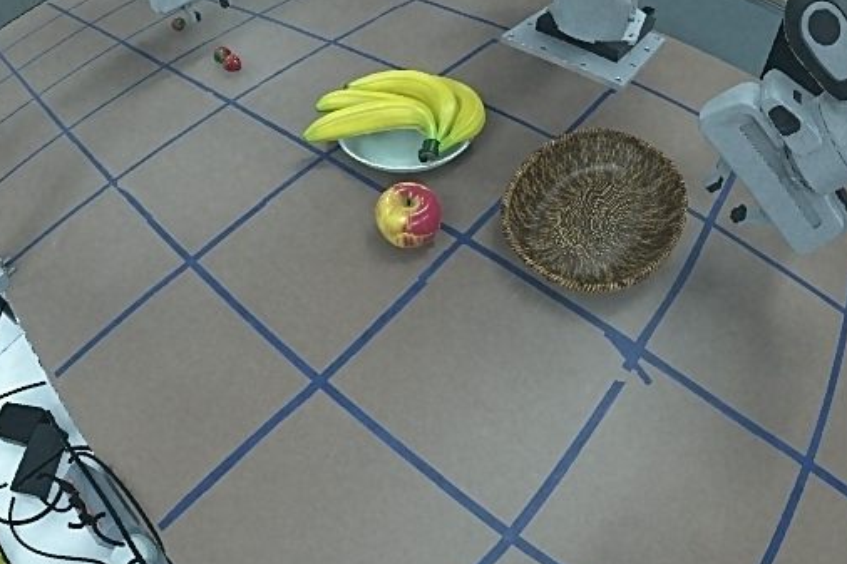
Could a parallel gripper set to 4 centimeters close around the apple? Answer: no
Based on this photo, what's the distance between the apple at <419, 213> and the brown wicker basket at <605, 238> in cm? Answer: 23.6
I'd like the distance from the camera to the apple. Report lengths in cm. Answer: 58.0
